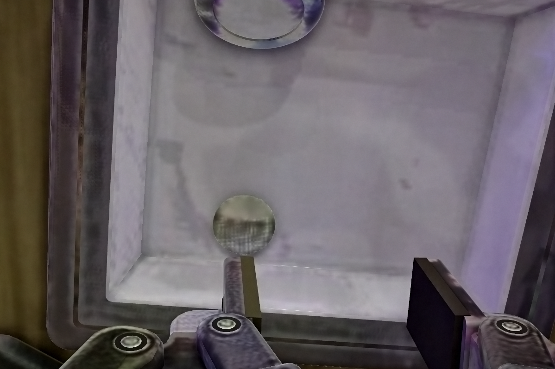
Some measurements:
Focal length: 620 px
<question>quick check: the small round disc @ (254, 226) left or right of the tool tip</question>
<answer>Looks like left.</answer>
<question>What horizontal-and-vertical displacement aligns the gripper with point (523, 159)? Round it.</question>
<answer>The move is 0.06m right and 0.03m up.</answer>
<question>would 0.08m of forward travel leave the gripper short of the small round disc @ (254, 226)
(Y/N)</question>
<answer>N</answer>
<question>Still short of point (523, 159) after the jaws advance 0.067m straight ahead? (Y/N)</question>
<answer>N</answer>
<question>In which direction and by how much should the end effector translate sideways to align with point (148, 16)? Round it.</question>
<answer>For point (148, 16): 0.05m left.</answer>
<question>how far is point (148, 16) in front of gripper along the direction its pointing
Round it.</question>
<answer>0.04m along the approach axis.</answer>
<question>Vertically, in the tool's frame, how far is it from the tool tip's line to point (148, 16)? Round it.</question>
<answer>It's 0.07m up.</answer>
